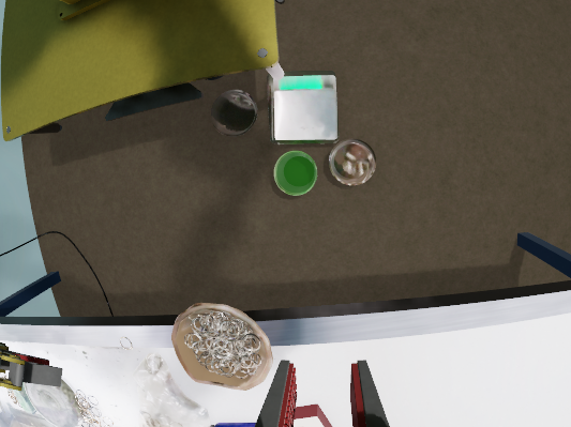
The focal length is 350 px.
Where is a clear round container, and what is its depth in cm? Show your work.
Location: (344, 166)
Endpoints: (329, 161), (376, 161)
Size in pixels = 376 − 329 = 47 px
Physical size ≈ 9.1 cm
Distance = focal length × physical size ÷ size in pixels = 350 × 9.1 ÷ 47 = 67.8 cm
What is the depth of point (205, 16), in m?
0.359
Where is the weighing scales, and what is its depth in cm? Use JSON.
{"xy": [317, 120], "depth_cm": 62.1}
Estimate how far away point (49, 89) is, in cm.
37.8
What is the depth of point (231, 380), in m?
0.360
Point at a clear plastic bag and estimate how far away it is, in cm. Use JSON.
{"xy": [164, 417], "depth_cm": 41.7}
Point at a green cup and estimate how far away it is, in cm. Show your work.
Location: (301, 171)
Endpoints: (295, 150), (295, 195)
Size in pixels = 195 − 150 = 45 px
Physical size ≈ 8.6 cm
Distance = focal length × physical size ÷ size in pixels = 350 × 8.6 ÷ 45 = 66.9 cm
